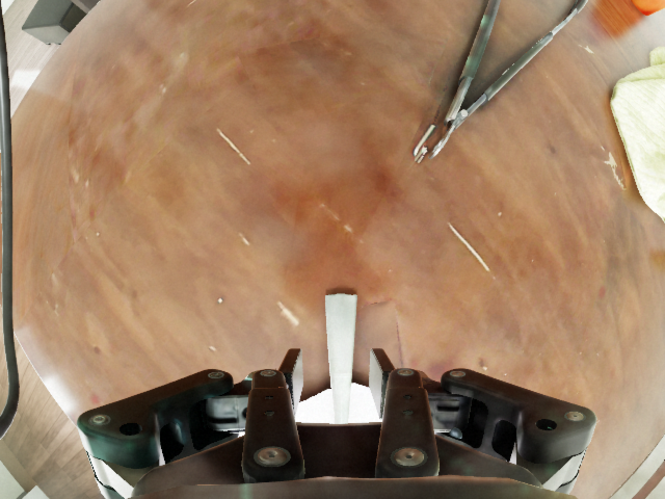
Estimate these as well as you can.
Looking through the camera, the spot at [393, 31] is about 18.3 centimetres away.
The camera is separated from the spot at [384, 52] by 18.5 centimetres.
A string stretched from the spot at [466, 432] to the spot at [529, 247] would measure 16.1 centimetres.
The depth at the spot at [368, 352] is 20.2 centimetres.
Of the spot at [466, 432] and the spot at [292, 280], the one farther from the camera is the spot at [292, 280].
